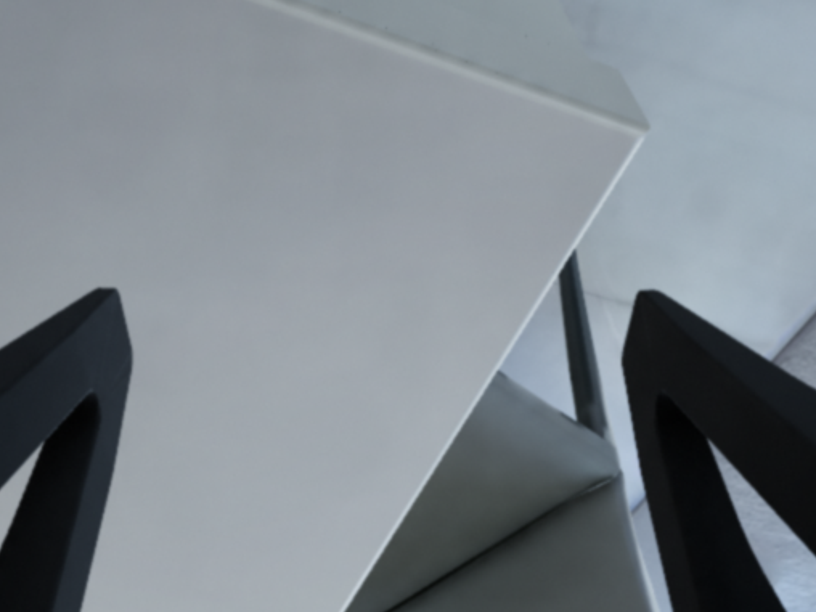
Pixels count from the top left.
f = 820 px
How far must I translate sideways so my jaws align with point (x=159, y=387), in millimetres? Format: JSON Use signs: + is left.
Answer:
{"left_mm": 75}
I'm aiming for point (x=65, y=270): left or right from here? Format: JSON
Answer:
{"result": "left"}
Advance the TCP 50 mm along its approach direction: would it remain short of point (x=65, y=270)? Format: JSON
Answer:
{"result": true}
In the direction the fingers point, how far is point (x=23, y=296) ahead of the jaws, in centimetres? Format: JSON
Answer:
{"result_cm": 10.6}
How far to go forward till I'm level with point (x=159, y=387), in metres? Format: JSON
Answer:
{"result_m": 0.106}
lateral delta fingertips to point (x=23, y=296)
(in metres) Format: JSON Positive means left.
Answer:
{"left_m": 0.110}
